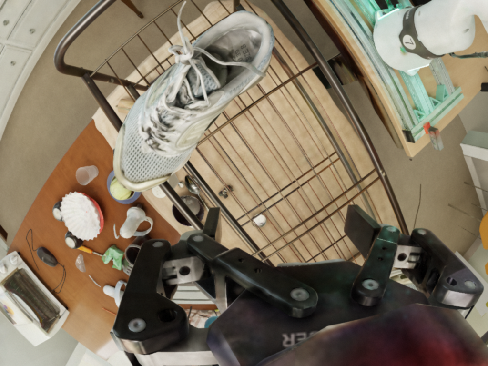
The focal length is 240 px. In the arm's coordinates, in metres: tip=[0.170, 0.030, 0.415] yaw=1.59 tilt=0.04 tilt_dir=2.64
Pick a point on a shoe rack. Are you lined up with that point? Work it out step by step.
Shoe rack: pixel (294, 81)
Where the gripper would land: (246, 141)
Error right in the image ~ 0.092 m
Error up in the image ~ 0.143 m
Image right, in the arm's axes = (cos(yaw), sin(yaw)) = (cos(1.59), sin(1.59)) = (-0.019, 1.000)
Image up, in the arm's axes = (-sin(yaw), cos(yaw)) = (-1.000, -0.019)
Move = error right * image right + error up * image up = 0.092 * (-0.019, 1.000) + 0.143 * (-1.000, -0.019) = (-0.145, 0.089) m
Goal = tip + move = (0.170, 0.030) + (-0.145, 0.089) = (0.025, 0.119) m
Length of the move = sqrt((-0.145)**2 + 0.089**2) = 0.170 m
Lined up (within 0.02 m)? 0.170 >= 0.02, so no
